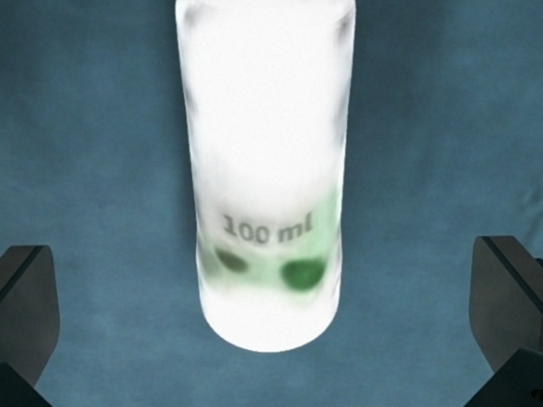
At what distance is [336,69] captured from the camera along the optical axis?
0.14 m

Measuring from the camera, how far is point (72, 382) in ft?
0.85

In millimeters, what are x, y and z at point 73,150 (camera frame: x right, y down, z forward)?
(-53, -14, 196)

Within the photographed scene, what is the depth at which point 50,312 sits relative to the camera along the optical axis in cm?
14.5

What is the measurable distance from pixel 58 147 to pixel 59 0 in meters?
0.04

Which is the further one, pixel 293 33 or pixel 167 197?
pixel 167 197

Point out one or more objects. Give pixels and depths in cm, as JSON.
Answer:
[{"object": "white bottle", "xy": [276, 157], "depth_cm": 15.1}]

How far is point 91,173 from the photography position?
0.20 metres

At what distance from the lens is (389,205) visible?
0.21 metres

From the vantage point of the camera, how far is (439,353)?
0.823ft

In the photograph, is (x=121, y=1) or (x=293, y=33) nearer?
(x=293, y=33)

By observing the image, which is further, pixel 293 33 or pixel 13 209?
pixel 13 209

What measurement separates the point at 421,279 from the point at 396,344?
3.1cm

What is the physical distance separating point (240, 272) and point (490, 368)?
0.412 feet

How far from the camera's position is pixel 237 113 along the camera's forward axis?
145 millimetres

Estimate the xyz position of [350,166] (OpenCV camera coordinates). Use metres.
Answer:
(0.022, -0.010, 0.200)

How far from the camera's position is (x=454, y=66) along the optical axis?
0.18 meters
